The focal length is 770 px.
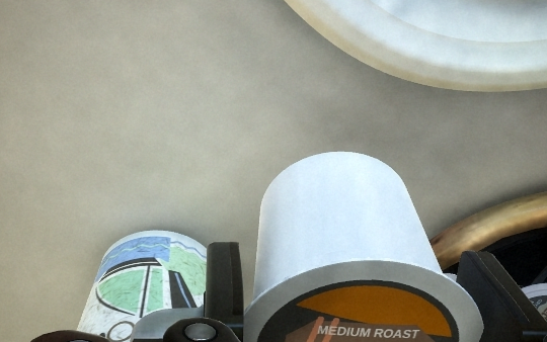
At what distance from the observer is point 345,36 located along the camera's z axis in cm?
28.3

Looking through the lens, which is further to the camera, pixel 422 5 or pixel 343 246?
pixel 422 5

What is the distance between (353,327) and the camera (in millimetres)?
149

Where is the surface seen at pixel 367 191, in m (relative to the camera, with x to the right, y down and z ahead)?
(0.020, 0.004, 0.165)

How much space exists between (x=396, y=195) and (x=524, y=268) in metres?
0.218

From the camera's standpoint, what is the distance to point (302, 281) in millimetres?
142

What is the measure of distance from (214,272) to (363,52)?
16.1cm

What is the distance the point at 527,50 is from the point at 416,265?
180 mm

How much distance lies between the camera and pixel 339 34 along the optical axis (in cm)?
28.3

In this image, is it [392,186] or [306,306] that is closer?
[306,306]

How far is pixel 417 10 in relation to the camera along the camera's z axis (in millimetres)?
289

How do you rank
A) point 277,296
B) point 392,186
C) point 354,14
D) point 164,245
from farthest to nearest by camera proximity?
1. point 164,245
2. point 354,14
3. point 392,186
4. point 277,296

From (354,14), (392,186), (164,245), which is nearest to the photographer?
(392,186)

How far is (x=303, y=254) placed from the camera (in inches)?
5.96

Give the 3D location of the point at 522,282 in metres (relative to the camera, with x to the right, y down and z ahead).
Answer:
(0.119, 0.054, 0.370)

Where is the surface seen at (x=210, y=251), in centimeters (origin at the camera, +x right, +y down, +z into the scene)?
(-1.3, 1.7, 15.8)

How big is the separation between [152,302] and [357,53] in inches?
5.22

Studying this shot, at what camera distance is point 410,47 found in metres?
0.288

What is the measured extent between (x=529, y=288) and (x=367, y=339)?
18.4cm

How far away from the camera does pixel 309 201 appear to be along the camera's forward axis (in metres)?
0.164

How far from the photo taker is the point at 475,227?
0.354m

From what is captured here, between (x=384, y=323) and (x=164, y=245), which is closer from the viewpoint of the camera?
(x=384, y=323)
